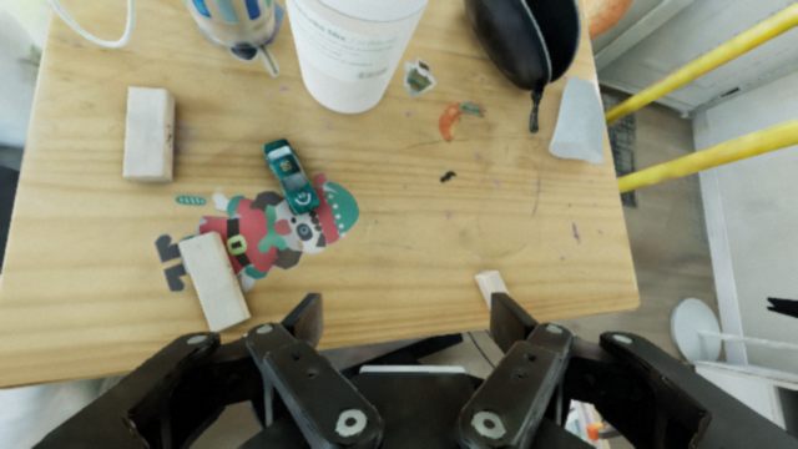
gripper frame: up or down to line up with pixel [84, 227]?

up

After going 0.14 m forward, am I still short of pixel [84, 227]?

no

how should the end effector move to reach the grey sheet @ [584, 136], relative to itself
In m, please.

right 0.222, up 0.132, forward 0.194

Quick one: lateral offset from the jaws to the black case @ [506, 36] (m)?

right 0.114

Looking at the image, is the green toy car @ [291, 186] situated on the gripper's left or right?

left

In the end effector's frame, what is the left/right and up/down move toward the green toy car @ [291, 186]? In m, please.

left 0.098, up 0.068

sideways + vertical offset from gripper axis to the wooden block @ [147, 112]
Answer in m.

left 0.206, up 0.126

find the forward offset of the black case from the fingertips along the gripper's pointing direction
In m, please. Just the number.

0.170

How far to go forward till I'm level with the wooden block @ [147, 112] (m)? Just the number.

0.079

